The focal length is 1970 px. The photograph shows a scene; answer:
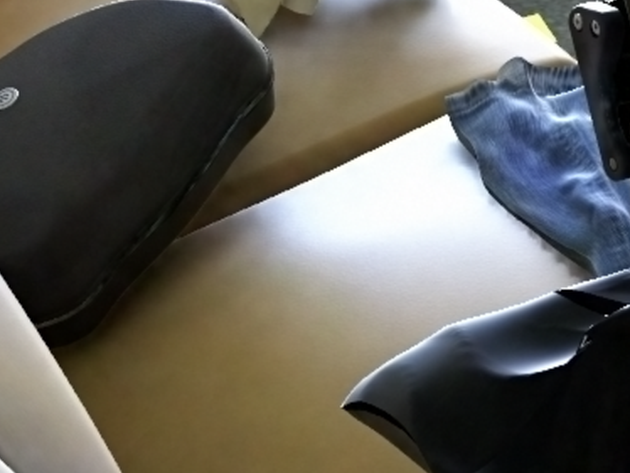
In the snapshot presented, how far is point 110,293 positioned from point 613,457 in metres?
0.666

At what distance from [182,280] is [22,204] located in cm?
11.4

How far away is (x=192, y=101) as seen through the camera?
1297 millimetres

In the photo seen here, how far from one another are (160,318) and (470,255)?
8.19 inches

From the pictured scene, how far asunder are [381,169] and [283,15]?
0.780ft

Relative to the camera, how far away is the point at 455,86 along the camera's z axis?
1.440 meters

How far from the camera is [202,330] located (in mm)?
1225

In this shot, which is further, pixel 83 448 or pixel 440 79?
pixel 440 79

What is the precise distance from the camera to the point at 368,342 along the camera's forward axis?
114.9 centimetres

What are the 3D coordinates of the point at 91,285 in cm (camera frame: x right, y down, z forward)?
(-14.1, 3.1, 125.2)

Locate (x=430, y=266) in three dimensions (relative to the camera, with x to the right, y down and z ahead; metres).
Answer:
(0.070, 0.018, 1.192)

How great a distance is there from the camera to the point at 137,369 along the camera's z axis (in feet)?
4.022

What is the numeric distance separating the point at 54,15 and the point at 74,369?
443mm

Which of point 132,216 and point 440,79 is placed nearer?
point 132,216

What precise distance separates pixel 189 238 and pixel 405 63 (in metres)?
0.232

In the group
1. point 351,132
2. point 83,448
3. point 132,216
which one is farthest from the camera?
point 351,132

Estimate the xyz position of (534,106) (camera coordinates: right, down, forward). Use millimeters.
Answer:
(146, -86, 1307)

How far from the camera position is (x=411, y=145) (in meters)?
1.365

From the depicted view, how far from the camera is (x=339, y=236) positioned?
1.257 m

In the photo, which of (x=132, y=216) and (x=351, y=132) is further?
(x=351, y=132)

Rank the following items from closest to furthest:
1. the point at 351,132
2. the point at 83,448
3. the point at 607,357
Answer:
the point at 607,357 → the point at 83,448 → the point at 351,132

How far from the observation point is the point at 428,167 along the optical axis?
51.77 inches

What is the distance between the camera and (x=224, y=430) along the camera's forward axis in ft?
3.747
